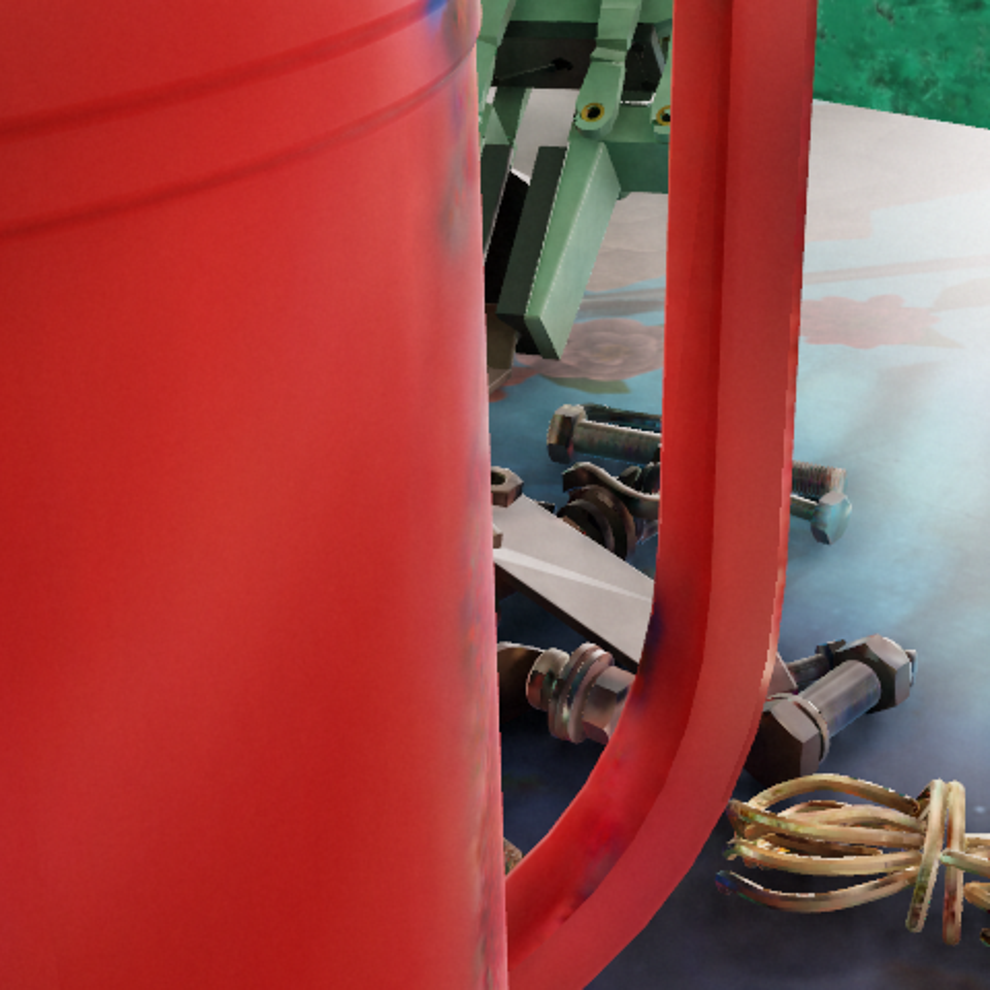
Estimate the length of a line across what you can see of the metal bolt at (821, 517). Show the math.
Physical span ~ 1.1 cm
Edge pixels: (794, 517), (849, 517)
Apparent span = 849 - 794 = 55 px
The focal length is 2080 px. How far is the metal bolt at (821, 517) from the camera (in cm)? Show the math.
Distance from the camera = focal length * physical span / apparent span = 2080 * 1.1 / 55 = 41.6 cm
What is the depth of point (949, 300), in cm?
55.3
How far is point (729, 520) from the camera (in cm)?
22.7
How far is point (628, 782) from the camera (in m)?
0.243
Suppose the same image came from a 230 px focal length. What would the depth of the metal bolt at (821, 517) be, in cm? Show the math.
Distance from the camera = focal length * physical span / apparent span = 230 * 1.1 / 55 = 4.6 cm
